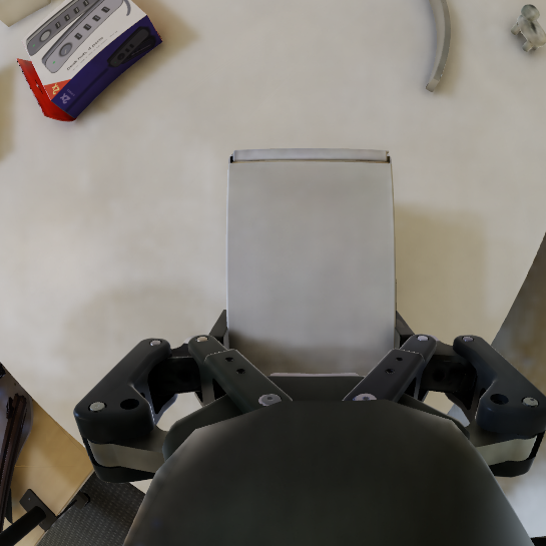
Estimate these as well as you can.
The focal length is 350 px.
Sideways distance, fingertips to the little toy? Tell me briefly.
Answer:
Should be 222 mm right.
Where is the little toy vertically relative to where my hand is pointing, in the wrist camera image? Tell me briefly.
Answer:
Around 262 mm up, I think.
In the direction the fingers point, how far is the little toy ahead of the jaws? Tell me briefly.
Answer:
Roughly 97 mm ahead of the tips.
